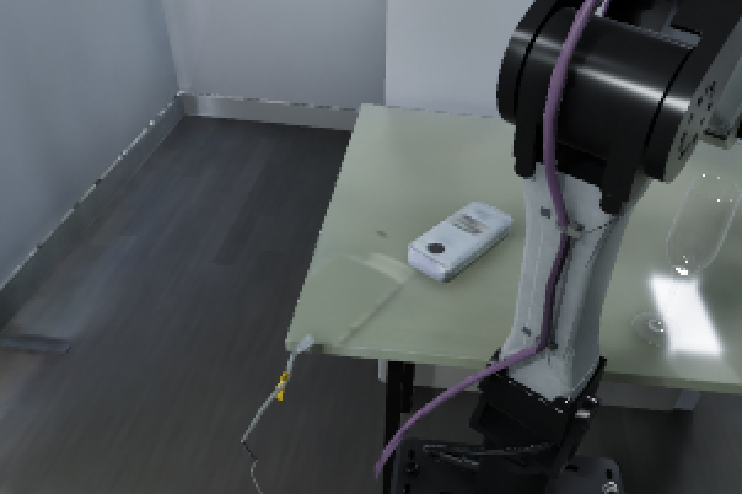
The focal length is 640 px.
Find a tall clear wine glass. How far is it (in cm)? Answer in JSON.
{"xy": [716, 205], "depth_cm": 60.5}
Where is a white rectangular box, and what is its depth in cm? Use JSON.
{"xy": [450, 259], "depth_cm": 76.8}
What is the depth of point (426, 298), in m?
0.756
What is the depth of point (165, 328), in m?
1.701
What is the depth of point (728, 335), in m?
0.747
